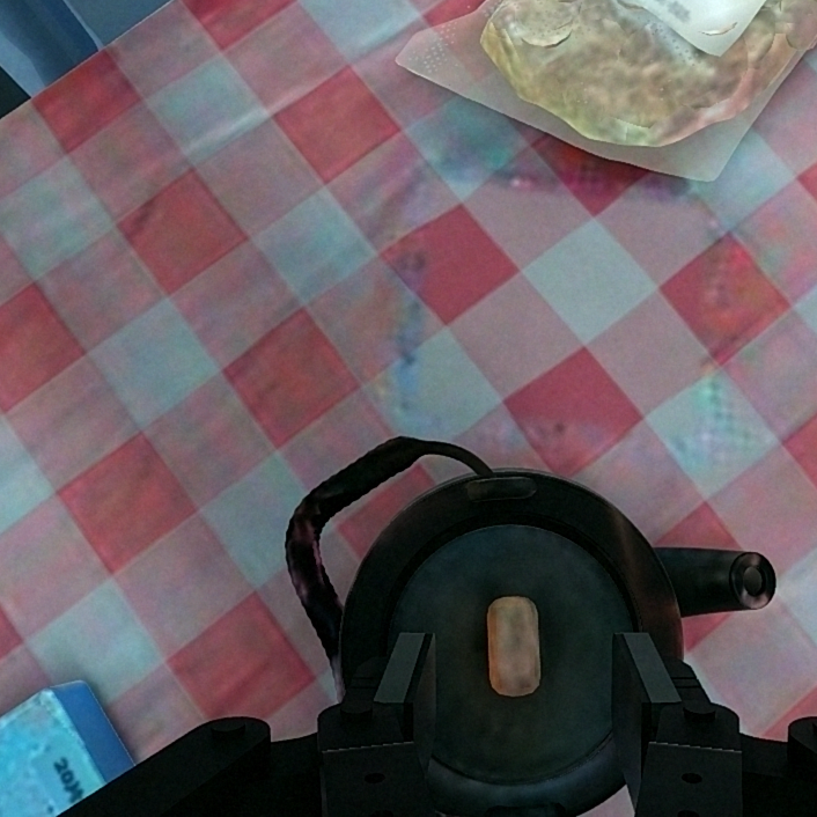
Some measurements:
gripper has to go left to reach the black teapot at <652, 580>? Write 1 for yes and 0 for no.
0

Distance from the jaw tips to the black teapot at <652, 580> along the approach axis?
About 4.4 centimeters.

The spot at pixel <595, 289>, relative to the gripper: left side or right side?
Right.

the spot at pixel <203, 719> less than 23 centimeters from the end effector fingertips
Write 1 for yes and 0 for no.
1

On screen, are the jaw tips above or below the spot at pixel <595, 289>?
Below.

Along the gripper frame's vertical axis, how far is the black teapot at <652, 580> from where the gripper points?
Up: 1.0 centimeters.

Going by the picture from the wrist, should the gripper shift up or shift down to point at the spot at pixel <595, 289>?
Up.

